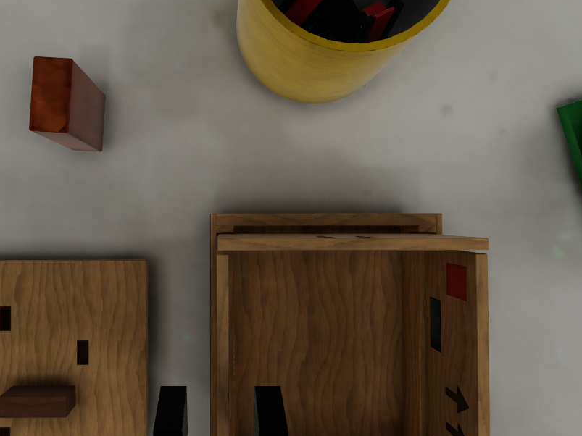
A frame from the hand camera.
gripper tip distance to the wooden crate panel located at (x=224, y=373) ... 1.4cm
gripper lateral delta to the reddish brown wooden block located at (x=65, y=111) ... 5.8cm to the left
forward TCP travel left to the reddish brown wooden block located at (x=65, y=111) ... 6.5cm
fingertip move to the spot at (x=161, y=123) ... 2.8cm to the left / 7.0cm up / 12.3cm forward
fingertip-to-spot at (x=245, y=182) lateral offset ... 1.2cm to the right
